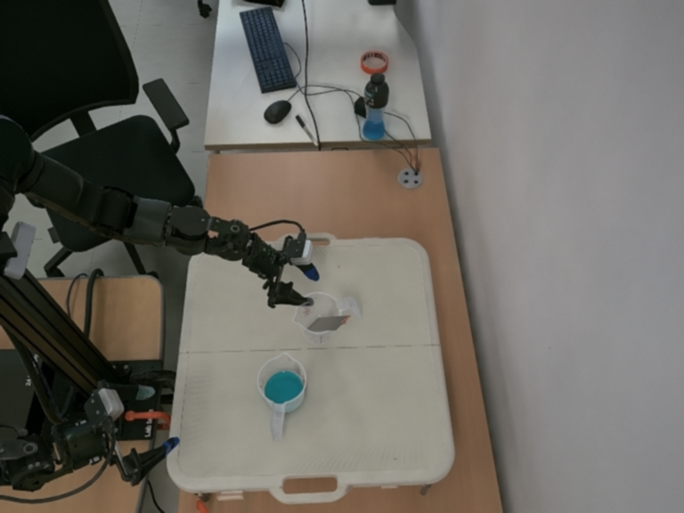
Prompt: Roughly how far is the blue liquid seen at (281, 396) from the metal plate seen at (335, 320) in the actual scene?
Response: 7.1 inches.

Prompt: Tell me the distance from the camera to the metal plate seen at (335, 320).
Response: 47.2 inches.

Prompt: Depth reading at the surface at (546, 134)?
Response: 41.3 inches.

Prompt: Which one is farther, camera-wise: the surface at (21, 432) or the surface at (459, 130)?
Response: The surface at (459, 130).

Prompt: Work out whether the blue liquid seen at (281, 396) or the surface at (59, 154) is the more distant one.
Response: The surface at (59, 154).

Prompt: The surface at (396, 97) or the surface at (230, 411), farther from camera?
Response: The surface at (396, 97).

